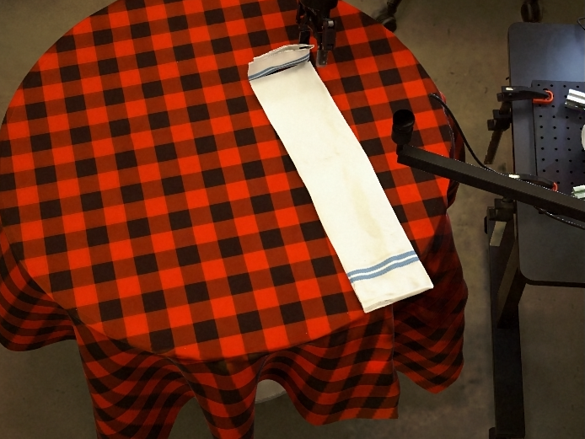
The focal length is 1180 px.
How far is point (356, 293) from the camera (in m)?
2.18
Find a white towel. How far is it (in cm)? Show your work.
Position in the image: (308, 107)
Opposite edges: (307, 190), (369, 160)
Apparent size = √((369 - 307)² + (190 - 160)²) = 69 px
Actual size ≈ 14.0 cm
Distance = focal length × actual size / apparent size = 1180 × 14.0 / 69 = 239.4 cm
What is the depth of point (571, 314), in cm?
297.2
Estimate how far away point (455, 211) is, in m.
3.14
